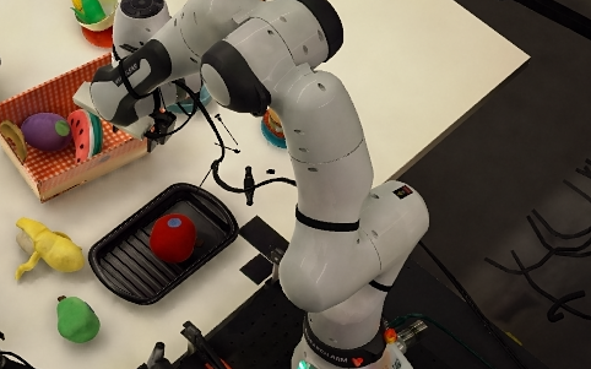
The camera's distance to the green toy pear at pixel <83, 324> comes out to 416 centimetres.
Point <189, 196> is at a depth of 437 centimetres.
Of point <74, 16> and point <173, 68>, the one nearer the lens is point <173, 68>.
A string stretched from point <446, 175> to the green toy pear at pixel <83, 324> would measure 143 centimetres.
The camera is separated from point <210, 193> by 436 centimetres.
